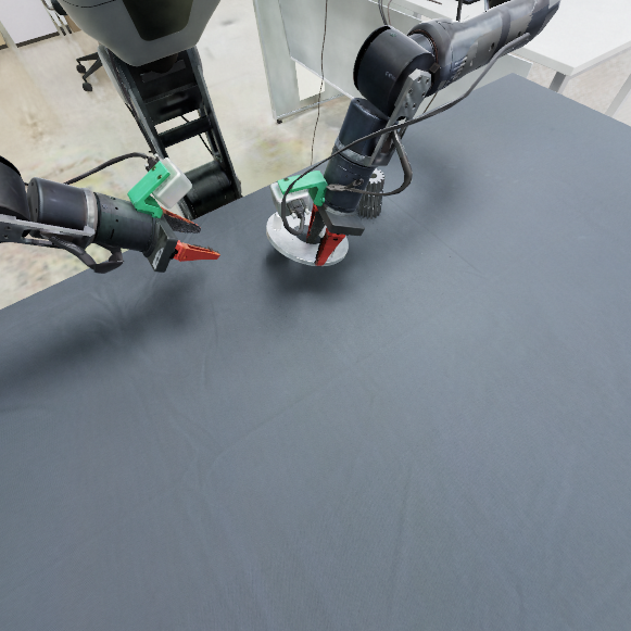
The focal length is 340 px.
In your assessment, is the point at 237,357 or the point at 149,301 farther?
the point at 149,301

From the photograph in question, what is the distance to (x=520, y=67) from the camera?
1.14 metres

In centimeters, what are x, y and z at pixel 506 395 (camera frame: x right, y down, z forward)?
(25.9, 11.2, 46.5)

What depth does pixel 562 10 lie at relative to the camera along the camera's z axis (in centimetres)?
146.2

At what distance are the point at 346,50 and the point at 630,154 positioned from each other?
4.891 feet

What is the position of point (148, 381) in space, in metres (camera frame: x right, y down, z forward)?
(-0.251, 0.101, 0.500)

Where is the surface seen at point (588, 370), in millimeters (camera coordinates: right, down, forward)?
(379, 79, 480)

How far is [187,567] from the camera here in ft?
1.22

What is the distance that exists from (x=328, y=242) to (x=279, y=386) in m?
0.21

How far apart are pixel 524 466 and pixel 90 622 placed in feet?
1.73

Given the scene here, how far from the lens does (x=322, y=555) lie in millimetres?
372

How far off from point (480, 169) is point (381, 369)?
0.51 meters

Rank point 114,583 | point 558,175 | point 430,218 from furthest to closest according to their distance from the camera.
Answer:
1. point 558,175
2. point 430,218
3. point 114,583

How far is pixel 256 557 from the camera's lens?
373mm

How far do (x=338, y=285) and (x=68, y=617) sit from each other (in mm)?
542

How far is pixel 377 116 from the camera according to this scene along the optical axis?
1.237 ft

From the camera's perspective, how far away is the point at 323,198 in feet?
1.47

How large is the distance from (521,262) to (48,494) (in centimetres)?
78.2

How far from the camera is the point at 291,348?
52.1 cm

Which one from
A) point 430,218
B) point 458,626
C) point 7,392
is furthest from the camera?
point 430,218

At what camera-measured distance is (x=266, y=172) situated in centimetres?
224.6

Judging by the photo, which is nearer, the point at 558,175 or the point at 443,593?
the point at 443,593
